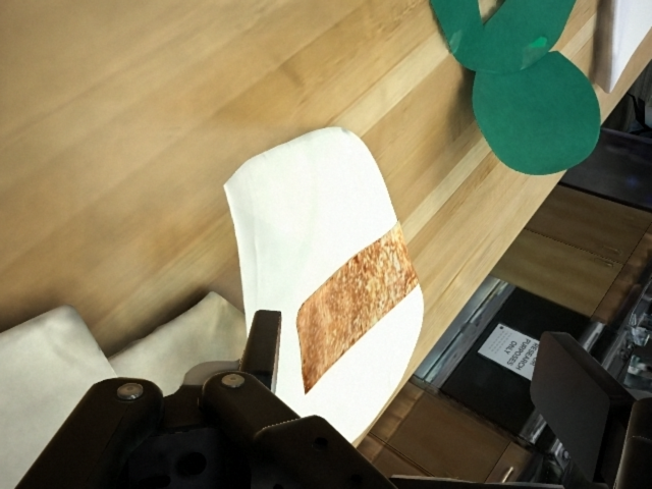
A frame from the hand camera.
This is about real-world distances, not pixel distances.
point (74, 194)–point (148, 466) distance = 161 millimetres
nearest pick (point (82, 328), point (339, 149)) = Point (82, 328)
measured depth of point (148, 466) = 104 millimetres
